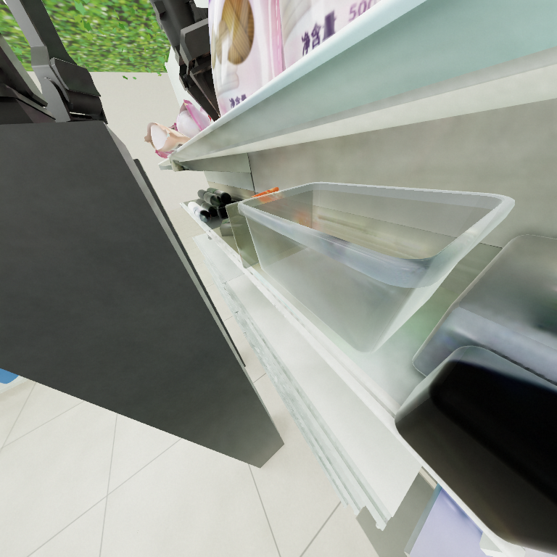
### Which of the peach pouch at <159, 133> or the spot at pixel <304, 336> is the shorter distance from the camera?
The spot at pixel <304, 336> is the nearer one.

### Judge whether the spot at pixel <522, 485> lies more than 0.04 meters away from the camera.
yes

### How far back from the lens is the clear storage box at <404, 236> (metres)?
It's 0.308 meters away.

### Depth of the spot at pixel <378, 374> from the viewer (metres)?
Somewhere near 0.215 meters.

